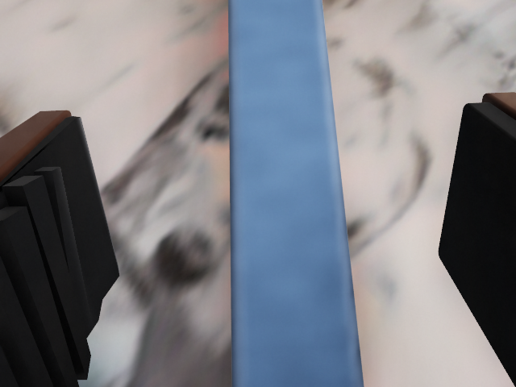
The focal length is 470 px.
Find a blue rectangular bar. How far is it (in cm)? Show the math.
Position in the image: (276, 137)
Endpoints: (229, 194), (343, 192)
Apparent span = √((343 - 229)² + (194 - 192)²) = 114 px
Physical span ≈ 1.6 cm
Distance from the camera = focal length · physical span / apparent span = 470 · 1.6 / 114 = 6.6 cm
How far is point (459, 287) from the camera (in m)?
0.066
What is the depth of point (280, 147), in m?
0.069
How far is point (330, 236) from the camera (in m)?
0.063
